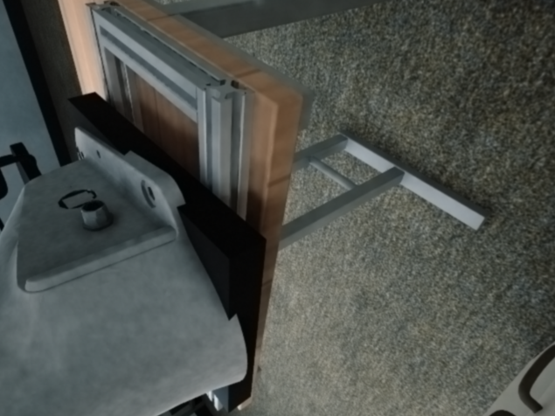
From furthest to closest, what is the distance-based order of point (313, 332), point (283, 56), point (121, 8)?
point (313, 332) > point (283, 56) > point (121, 8)

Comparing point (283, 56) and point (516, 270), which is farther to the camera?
point (283, 56)

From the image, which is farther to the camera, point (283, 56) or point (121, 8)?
point (283, 56)

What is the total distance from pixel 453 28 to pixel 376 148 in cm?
23.1

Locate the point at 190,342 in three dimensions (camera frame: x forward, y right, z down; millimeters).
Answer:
(193, -46, 71)

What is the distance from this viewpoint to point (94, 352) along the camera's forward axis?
170 mm

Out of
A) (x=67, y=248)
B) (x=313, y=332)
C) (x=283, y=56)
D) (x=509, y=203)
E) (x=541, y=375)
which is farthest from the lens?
(x=313, y=332)

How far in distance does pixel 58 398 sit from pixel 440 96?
0.673 m

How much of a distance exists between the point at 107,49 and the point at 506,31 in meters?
0.533

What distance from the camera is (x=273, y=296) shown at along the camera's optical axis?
134.6 centimetres

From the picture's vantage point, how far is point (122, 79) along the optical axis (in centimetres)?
28.6

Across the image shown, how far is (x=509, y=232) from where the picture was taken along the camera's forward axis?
2.175 feet

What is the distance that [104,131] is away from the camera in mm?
248

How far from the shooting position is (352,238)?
0.937 m

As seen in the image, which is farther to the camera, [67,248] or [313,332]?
[313,332]

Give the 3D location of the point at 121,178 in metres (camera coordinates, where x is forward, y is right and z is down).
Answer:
(0.238, -0.099, -0.018)

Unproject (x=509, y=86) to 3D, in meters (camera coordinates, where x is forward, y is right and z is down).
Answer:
(0.596, 0.313, -0.163)

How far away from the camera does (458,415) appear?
0.888m

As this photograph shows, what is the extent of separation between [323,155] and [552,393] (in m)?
0.538

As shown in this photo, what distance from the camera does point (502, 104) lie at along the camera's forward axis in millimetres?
610

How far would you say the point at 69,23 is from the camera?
0.364 m

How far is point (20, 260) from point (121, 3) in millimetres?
182

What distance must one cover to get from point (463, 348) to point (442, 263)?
192mm
